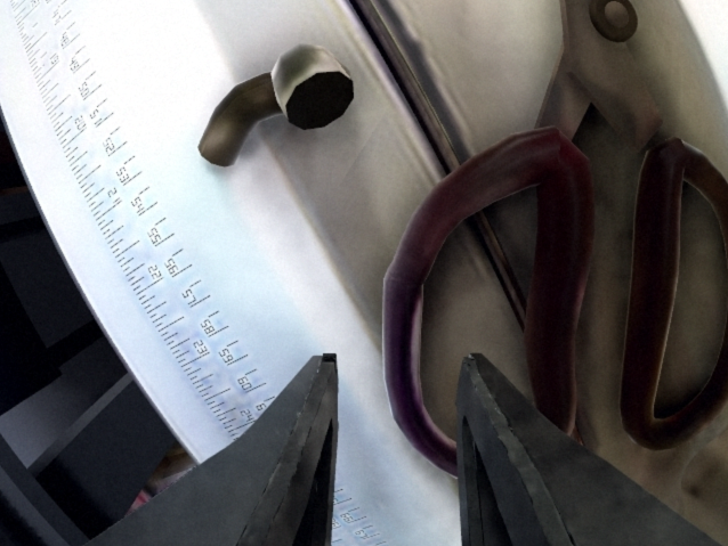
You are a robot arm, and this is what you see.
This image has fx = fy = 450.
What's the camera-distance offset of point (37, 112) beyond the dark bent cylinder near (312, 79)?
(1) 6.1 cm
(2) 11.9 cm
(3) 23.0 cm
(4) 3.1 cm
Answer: 4
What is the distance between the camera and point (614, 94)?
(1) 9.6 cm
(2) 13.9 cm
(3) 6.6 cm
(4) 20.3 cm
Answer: 1
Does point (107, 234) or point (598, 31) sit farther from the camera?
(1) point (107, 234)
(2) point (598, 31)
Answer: 1
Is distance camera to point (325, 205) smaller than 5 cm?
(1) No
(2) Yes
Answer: 1
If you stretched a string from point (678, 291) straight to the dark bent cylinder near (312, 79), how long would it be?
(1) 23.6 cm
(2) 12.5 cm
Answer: 2
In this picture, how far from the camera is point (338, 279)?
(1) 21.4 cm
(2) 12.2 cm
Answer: 2
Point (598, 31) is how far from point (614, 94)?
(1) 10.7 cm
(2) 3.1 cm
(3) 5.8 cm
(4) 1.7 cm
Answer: 4
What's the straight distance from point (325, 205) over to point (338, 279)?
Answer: 2.0 cm.
